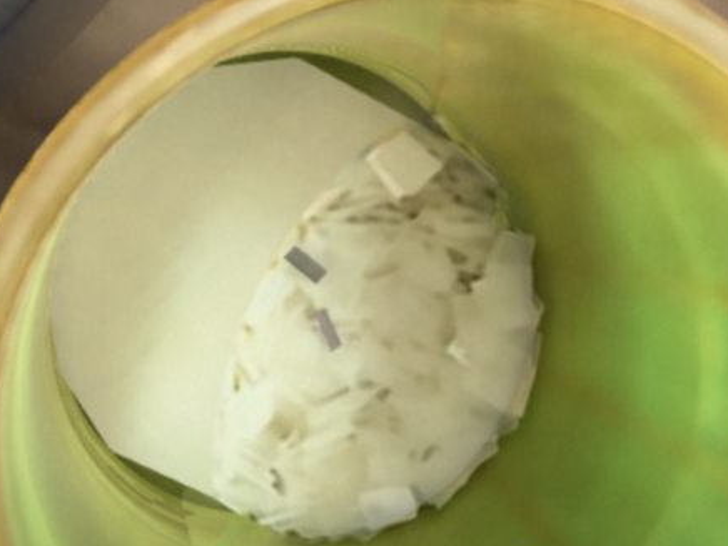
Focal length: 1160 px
Looking through the camera, pixel (606,288) is about twenty inches away.
Pixel (237,449) lies at roughly twenty-three inches from the camera.
The distance from pixel (326,279) to pixel (216,540) is six inches.
